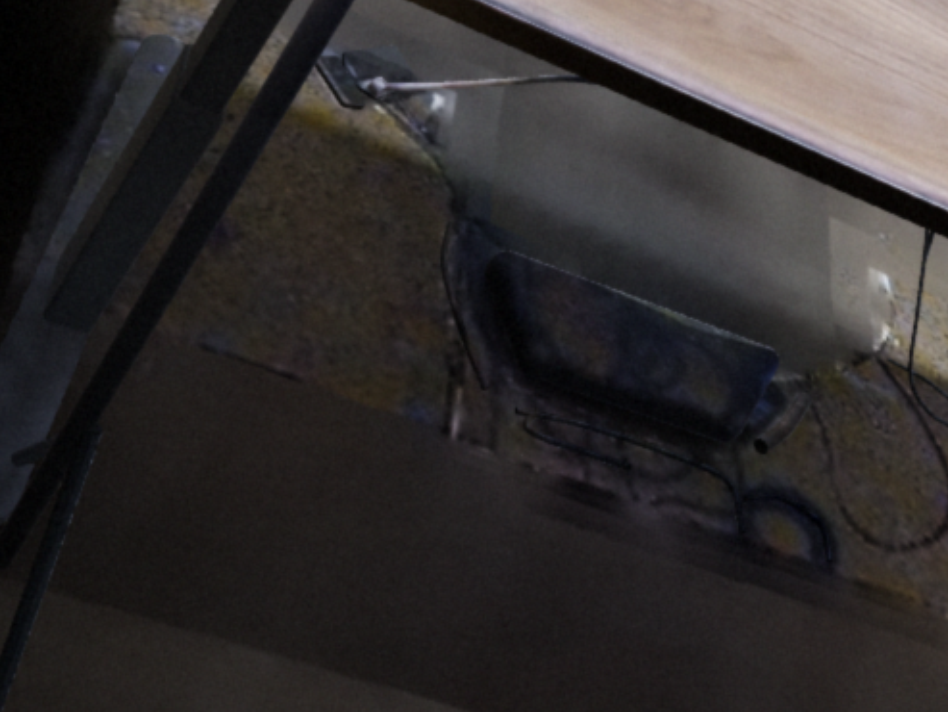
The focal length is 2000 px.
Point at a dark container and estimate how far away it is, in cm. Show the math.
Pixel: (573, 339)
Endpoints: (494, 303), (758, 402)
Apparent size = sqrt((758 - 494)^2 + (402 - 303)^2) = 282 px
Actual size: about 34.9 cm
Depth = focal length * actual size / apparent size = 2000 * 34.9 / 282 = 247.5 cm
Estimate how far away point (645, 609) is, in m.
2.208
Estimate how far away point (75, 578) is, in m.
1.858
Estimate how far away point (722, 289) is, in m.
2.591
